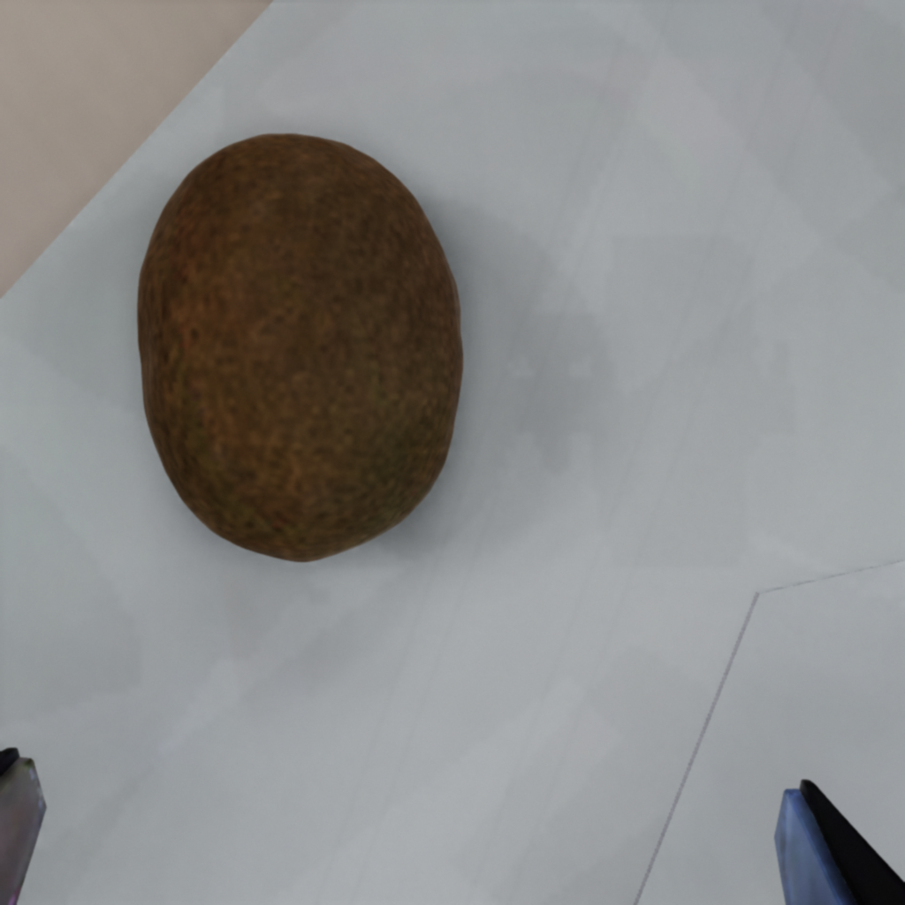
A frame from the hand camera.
Moving forward 10 centimeters along where it's aimed, does the hand stay short of the brown kiwi? True or false? False
What do the fingertips have to move, sideways, up/down and forward/back, to reach the spot at <153, 381>? Report lengths in centimeters. Tell me briefly. You'd move 4.5 centimeters left, 2.2 centimeters up and 6.4 centimeters forward.
What lateral correction lines the TCP up with the brown kiwi? Report lengths in centimeters. Tell me briefly. From here, 2.6 centimeters left.
The spot at <340, 111> - right of the hand or not? True or false? False
